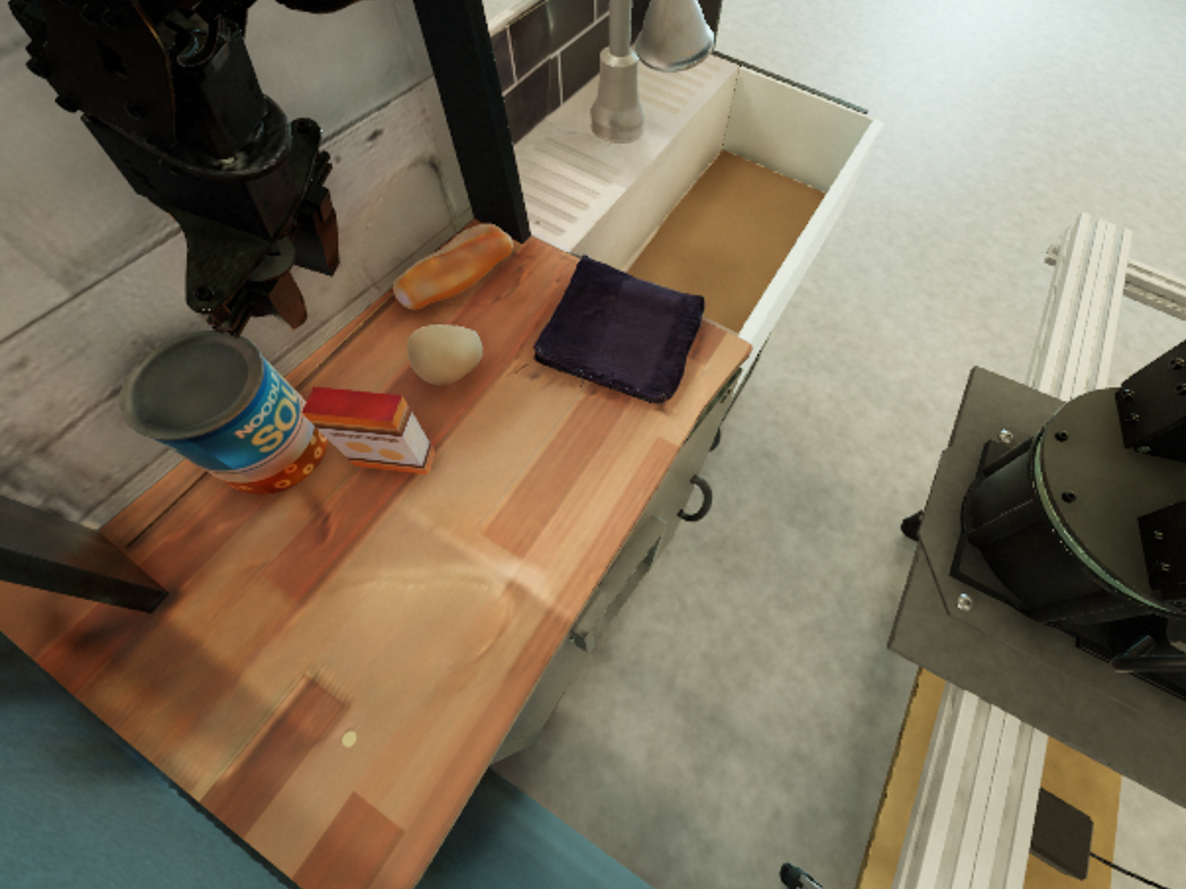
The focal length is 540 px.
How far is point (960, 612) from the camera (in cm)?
26.9
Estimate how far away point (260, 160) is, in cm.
18.9
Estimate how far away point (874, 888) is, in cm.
55.3
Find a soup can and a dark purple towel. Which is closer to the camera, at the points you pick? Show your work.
Soup can: at (215, 408), depth ~ 27.2 cm
Dark purple towel: at (636, 325), depth ~ 40.7 cm
Compare the depths: 27.2 < 40.7
Closer to the camera: soup can
